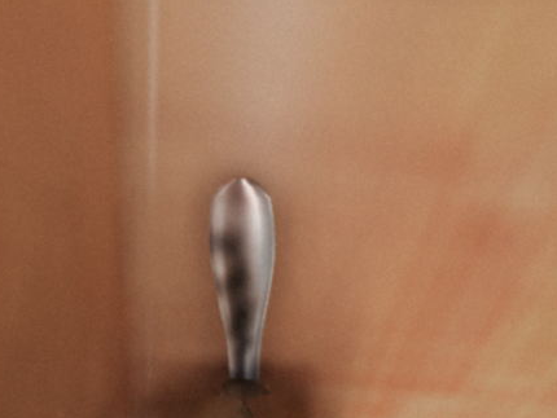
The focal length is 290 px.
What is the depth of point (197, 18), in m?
0.063
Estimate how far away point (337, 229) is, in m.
0.082
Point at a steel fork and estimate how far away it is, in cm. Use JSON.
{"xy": [240, 206], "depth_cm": 7.1}
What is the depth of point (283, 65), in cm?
6.6
